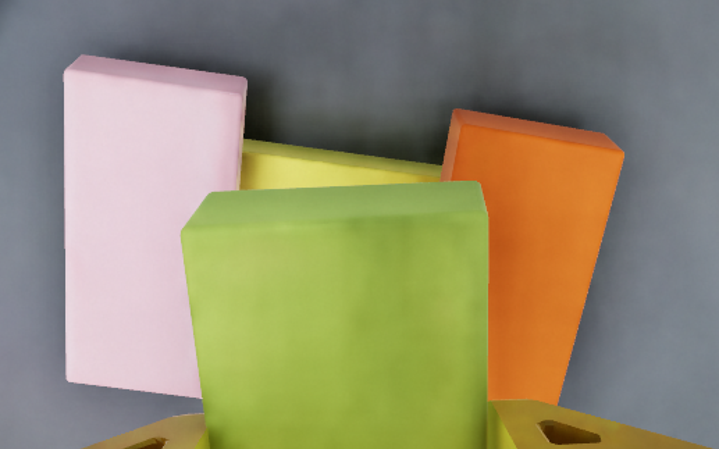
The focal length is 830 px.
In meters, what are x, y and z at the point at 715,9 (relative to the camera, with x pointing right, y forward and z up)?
(0.069, 0.160, 0.042)

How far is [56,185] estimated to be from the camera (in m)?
0.175

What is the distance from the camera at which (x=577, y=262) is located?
152mm

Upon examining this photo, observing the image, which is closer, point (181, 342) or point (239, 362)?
point (239, 362)

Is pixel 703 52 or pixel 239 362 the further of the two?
pixel 703 52

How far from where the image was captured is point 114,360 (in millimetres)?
161

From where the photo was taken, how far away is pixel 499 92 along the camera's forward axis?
0.166 metres

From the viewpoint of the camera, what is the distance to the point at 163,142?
14.5 centimetres

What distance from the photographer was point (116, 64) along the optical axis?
0.486ft

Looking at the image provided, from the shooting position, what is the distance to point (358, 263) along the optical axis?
0.273 feet

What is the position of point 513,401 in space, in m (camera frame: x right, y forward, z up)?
(0.017, 0.091, -0.020)

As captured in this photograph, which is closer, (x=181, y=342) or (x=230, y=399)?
(x=230, y=399)

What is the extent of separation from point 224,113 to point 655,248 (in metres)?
0.097

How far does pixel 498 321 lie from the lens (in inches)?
6.18

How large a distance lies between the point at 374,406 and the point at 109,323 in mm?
85

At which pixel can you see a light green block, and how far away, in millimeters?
(295, 424), 89 millimeters

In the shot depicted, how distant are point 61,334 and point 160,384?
37 millimetres
